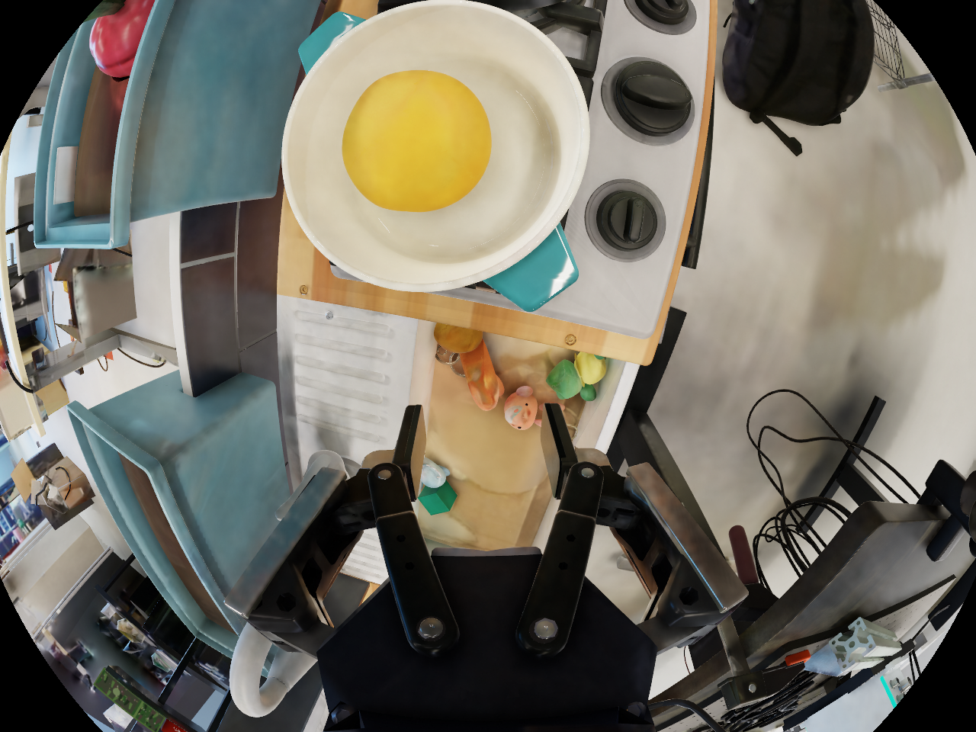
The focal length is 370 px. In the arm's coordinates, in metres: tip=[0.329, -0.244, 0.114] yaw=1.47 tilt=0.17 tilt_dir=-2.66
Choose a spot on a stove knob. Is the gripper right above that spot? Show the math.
Stove knob: at (656, 93)
Spot straight below the gripper: (504, 318)
Error right in the image ≈ 0.087 m
Error up in the image ≈ 0.163 m
Image right, in the arm's axes = (cos(yaw), sin(yaw)) = (cos(1.47), sin(1.47)) = (0.101, 0.995)
Image up, in the arm's axes = (-sin(yaw), cos(yaw)) = (-0.995, 0.101)
Move = error right × image right + error up × image up = 0.087 × (0.101, 0.995) + 0.163 × (-0.995, 0.101) = (-0.153, 0.103) m
New position = tip + move = (0.329, -0.244) + (-0.153, 0.103) = (0.176, -0.141) m
Length of the move = √((-0.153)² + 0.103²) = 0.184 m
Lined up (within 0.02 m)? 0.184 ≥ 0.02, so no
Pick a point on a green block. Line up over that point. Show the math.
Green block: at (434, 505)
Spot straight below the gripper: (504, 318)
Error right in the image ≈ -0.076 m
Error up in the image ≈ -0.215 m
Image right, in the arm's axes = (cos(yaw), sin(yaw)) = (cos(1.47), sin(1.47)) = (0.101, 0.995)
Image up, in the arm's axes = (-sin(yaw), cos(yaw)) = (-0.995, 0.101)
Move = error right × image right + error up × image up = -0.076 × (0.101, 0.995) + (-0.215) × (-0.995, 0.101) = (0.206, -0.097) m
New position = tip + move = (0.329, -0.244) + (0.206, -0.097) = (0.535, -0.341) m
Length of the move = √(0.206² + (-0.097)²) = 0.228 m
Lined up before the move (within 0.02 m)? 0.228 ≥ 0.02, so no
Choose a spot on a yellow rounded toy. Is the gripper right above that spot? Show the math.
Yellow rounded toy: at (390, 132)
Spot straight below the gripper: (504, 318)
Error right in the image ≈ -0.031 m
Error up in the image ≈ 0.118 m
Image right, in the arm's axes = (cos(yaw), sin(yaw)) = (cos(1.47), sin(1.47)) = (0.101, 0.995)
Image up, in the arm's axes = (-sin(yaw), cos(yaw)) = (-0.995, 0.101)
Move = error right × image right + error up × image up = -0.031 × (0.101, 0.995) + 0.118 × (-0.995, 0.101) = (-0.121, -0.019) m
New position = tip + move = (0.329, -0.244) + (-0.121, -0.019) = (0.208, -0.263) m
Length of the move = √((-0.121)² + (-0.019)²) = 0.122 m
Lined up (within 0.02 m)? 0.122 ≥ 0.02, so no
